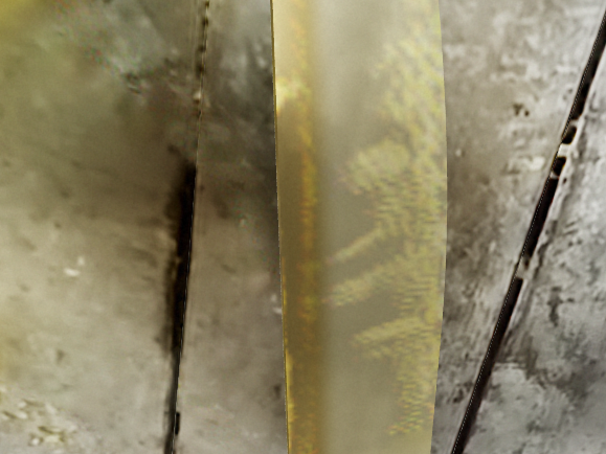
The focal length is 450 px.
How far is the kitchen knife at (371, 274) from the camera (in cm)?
6.0
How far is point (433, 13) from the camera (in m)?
0.049
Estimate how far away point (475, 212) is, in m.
0.113
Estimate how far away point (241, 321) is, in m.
0.119
